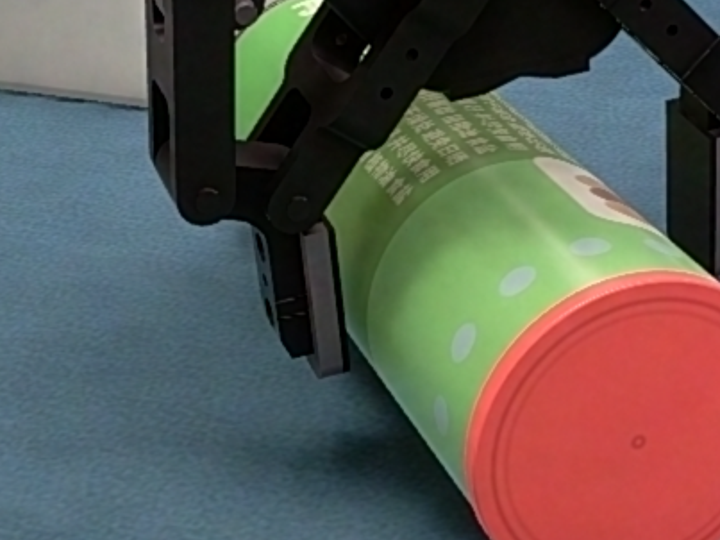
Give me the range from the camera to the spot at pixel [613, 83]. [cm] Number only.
62.2
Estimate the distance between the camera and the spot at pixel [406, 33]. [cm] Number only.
36.9
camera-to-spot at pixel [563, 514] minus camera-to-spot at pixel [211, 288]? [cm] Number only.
-15.1
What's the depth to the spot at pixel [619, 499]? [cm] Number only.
36.2
